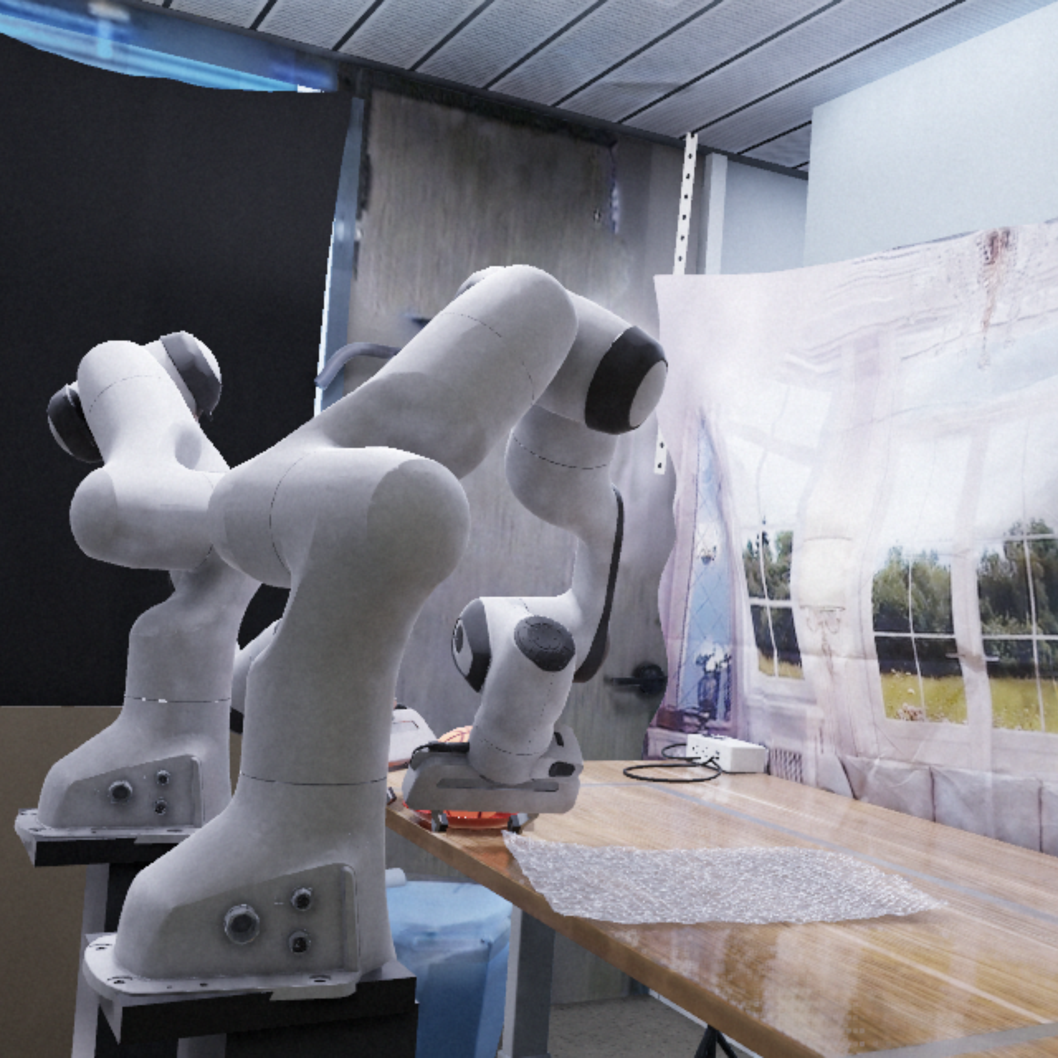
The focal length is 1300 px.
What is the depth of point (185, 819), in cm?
136.2
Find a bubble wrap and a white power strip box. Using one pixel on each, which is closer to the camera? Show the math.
Bubble wrap: at (757, 885), depth: about 138.7 cm
White power strip box: at (741, 759), depth: about 217.4 cm
Compare the depths: 138.7 < 217.4
Answer: bubble wrap
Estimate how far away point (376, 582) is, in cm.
90.8
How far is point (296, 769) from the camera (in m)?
0.936
